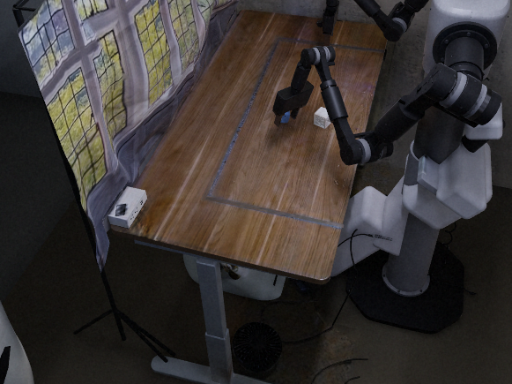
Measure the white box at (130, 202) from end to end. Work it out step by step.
Actual size ≈ 14.7 cm
Edge pixels: (116, 225), (139, 189)
Size in the image = √((139 - 116)² + (225 - 189)²) = 43 px
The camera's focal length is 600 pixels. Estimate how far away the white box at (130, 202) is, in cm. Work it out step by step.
Distance = focal length × actual size / size in the image = 600 × 14.7 / 43 = 205.1 cm
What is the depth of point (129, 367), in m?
2.521
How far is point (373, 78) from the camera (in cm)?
250.0
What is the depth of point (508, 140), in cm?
297.9
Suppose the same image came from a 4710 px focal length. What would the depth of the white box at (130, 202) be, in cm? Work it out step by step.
Distance = focal length × actual size / size in the image = 4710 × 14.7 / 43 = 1610.2 cm
